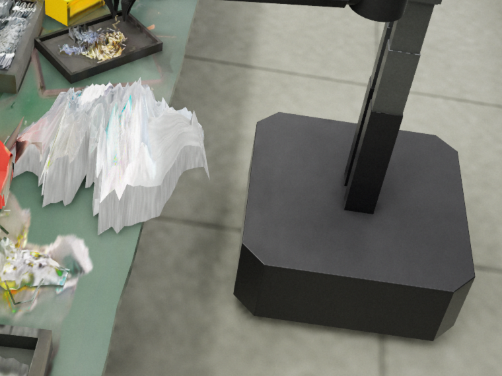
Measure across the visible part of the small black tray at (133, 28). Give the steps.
True size ≈ 24.4 cm
Opposite edges: (49, 61), (148, 29)
Size in pixels = √((148 − 49)² + (61 − 29)²) = 104 px
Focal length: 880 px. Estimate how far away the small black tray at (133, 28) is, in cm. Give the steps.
Distance = focal length × true size ÷ size in pixels = 880 × 24.4 ÷ 104 = 206.5 cm
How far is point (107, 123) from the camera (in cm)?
163.8
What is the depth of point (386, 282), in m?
2.22
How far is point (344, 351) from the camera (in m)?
2.34
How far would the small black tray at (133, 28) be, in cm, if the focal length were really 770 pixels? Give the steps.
Distance = focal length × true size ÷ size in pixels = 770 × 24.4 ÷ 104 = 180.7 cm
